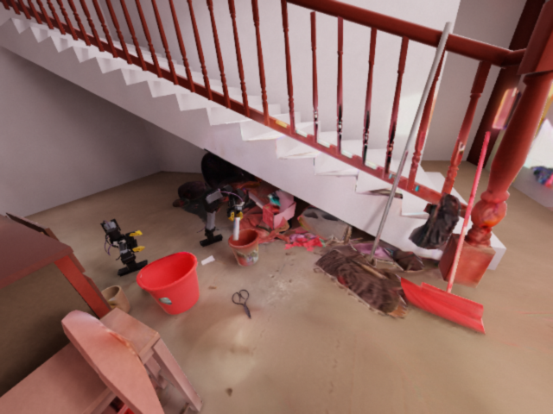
### depth from camera for the pinkish-red scraps at (309, 247)
approximately 159.3 cm

### depth from camera for the red flower pot at (242, 249)
approximately 137.1 cm

### depth from camera for the mop at (387, 295)
approximately 111.5 cm

